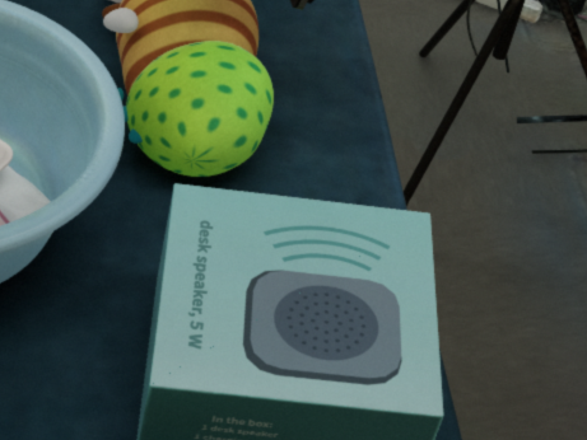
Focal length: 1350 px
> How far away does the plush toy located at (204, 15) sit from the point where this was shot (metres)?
0.981 meters
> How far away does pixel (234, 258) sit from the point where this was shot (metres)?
0.803 meters
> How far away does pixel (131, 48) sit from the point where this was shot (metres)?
0.990 meters
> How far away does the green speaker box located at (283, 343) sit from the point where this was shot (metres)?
0.762 meters
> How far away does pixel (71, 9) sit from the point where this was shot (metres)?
1.096 meters
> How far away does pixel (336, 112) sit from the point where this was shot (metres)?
1.056 meters
